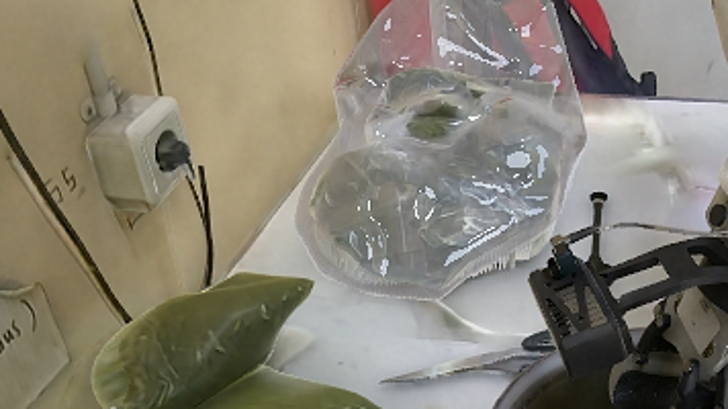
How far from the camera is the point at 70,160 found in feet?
2.480

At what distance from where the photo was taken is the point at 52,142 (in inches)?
28.90

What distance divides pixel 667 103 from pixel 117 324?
744mm

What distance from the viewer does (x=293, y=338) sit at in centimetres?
85.3

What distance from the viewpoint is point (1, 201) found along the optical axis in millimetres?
688

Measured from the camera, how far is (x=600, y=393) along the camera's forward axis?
61.9cm

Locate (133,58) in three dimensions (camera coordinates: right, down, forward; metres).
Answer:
(-0.208, -0.133, 0.824)

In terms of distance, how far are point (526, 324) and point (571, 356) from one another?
0.377 metres

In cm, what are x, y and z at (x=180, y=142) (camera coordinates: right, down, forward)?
(-16.1, -5.5, 79.5)

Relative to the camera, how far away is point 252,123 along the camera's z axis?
40.80 inches

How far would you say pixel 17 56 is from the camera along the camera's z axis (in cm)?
69.2

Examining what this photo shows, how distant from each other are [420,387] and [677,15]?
5.786 feet

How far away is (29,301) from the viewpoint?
2.372 feet
